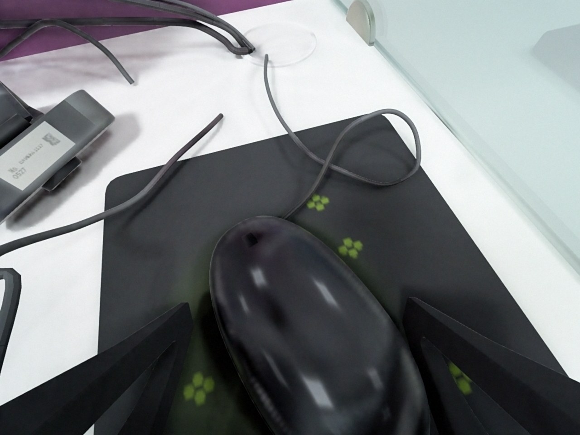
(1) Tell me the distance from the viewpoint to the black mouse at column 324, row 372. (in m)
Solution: Approximately 0.075 meters.
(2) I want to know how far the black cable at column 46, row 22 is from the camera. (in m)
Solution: Approximately 0.180 meters.
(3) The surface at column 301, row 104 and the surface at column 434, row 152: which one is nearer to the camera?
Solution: The surface at column 434, row 152.
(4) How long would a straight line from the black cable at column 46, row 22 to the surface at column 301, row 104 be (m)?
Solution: Approximately 0.186 meters.
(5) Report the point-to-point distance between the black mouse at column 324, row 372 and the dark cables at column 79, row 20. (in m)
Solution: Approximately 0.277 meters.
